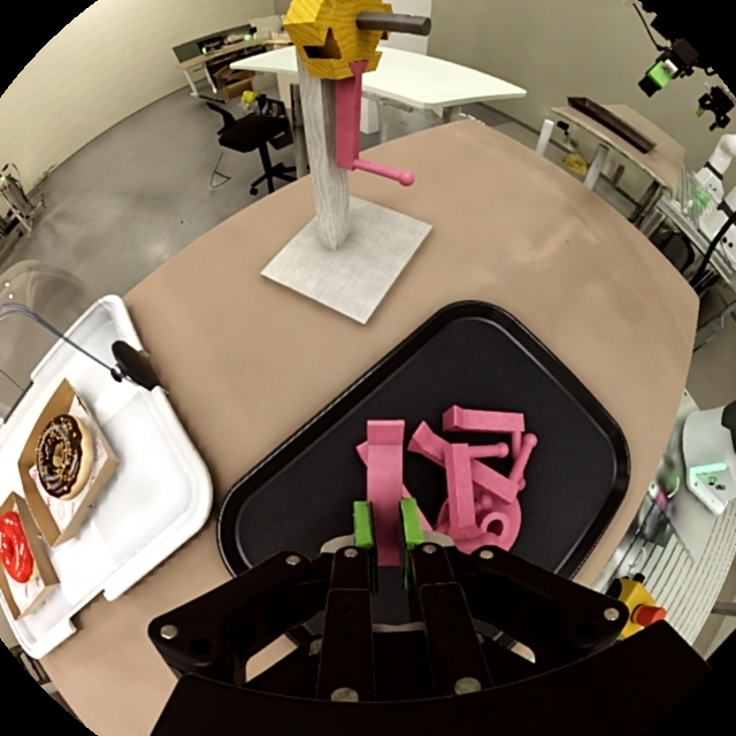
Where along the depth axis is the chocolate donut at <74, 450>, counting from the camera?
~0.204 m

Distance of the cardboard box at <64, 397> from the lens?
~0.239 m

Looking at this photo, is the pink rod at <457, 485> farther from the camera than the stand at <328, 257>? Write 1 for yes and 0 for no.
0

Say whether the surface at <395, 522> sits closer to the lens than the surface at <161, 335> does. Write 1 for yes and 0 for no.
1

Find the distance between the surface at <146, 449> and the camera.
~0.242 m

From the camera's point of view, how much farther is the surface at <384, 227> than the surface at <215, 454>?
~0.091 m

